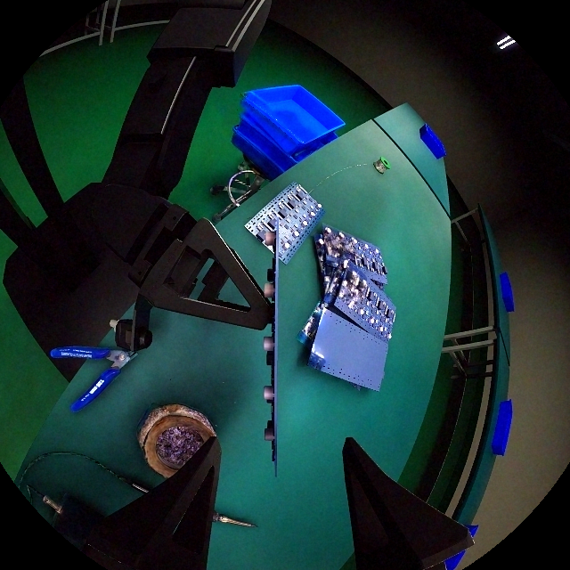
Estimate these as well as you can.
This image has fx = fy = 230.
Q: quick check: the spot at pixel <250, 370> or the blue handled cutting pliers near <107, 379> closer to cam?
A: The blue handled cutting pliers near <107, 379>
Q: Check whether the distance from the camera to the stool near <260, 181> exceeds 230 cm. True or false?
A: False
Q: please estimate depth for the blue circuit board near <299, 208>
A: 47.4 cm
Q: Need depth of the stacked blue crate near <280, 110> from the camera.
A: 74.4 cm
